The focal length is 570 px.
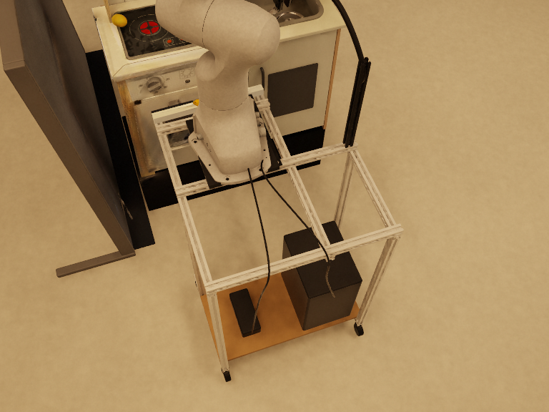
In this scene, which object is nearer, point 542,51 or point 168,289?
point 168,289

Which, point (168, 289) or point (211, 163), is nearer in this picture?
point (211, 163)

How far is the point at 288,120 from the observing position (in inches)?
75.20

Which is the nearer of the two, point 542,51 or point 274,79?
point 274,79

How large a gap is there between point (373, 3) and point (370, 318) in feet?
5.15

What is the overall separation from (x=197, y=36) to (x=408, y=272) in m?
1.21

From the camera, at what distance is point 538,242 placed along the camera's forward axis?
6.704ft

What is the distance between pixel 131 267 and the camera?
6.430 ft

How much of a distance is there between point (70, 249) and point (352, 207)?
1006mm

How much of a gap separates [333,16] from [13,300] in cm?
135.3

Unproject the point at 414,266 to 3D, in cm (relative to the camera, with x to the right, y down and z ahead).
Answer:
(48.7, 20.9, 198.3)

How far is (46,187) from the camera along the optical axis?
2123 mm

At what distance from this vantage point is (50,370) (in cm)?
177.3

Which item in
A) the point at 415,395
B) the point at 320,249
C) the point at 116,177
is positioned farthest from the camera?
the point at 116,177

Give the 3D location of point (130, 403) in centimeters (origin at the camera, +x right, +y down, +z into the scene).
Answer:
(-43.1, 59.0, 172.7)

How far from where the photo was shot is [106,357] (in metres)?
1.80

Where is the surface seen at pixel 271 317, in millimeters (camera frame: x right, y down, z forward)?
(-8, 346, 1786)

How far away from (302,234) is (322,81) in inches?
19.91

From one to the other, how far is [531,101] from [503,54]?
28.4cm

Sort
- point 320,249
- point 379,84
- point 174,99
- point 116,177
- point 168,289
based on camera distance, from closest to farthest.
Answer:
1. point 320,249
2. point 174,99
3. point 168,289
4. point 116,177
5. point 379,84

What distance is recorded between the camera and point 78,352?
1805 millimetres

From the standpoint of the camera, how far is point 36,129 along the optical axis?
2.27 m

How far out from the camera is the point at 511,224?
81.84 inches
